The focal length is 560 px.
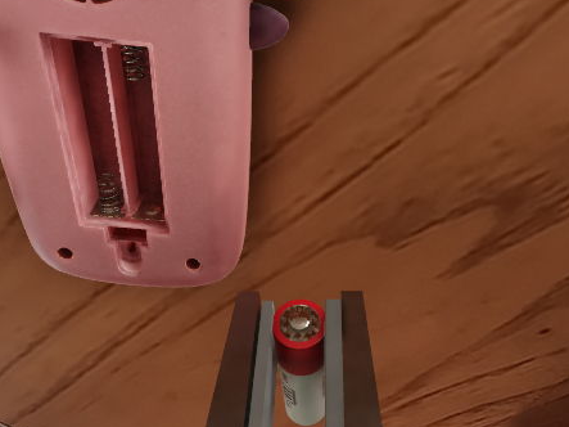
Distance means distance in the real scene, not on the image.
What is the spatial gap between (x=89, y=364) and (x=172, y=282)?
0.09 m

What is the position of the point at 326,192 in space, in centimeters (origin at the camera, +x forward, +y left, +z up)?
(17.8, -1.4, 0.7)

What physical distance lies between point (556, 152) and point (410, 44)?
0.06m

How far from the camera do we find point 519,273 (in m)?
0.19

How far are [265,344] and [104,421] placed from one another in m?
0.19

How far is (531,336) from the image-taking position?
0.21 metres

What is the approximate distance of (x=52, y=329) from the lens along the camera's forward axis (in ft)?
0.73

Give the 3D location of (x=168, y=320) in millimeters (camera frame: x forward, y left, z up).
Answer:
(216, 44, -41)

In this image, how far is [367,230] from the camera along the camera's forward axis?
0.18 metres

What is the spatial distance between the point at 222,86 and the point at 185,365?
0.443 feet

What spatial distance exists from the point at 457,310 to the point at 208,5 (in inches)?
5.43

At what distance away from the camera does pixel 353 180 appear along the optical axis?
0.572 ft

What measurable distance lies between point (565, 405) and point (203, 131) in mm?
194

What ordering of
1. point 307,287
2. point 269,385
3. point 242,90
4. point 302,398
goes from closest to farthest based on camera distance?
point 269,385, point 302,398, point 242,90, point 307,287

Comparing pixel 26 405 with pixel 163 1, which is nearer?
pixel 163 1

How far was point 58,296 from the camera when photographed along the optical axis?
0.699 feet

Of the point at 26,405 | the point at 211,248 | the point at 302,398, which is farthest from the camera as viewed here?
the point at 26,405

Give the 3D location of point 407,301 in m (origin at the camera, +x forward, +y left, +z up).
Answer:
(0.201, -0.046, -0.033)

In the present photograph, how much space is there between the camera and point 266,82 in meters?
0.16

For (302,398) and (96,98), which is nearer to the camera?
(302,398)

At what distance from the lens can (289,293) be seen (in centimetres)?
20.3

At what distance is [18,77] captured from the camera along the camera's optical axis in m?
0.14

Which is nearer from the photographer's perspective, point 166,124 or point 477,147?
point 166,124
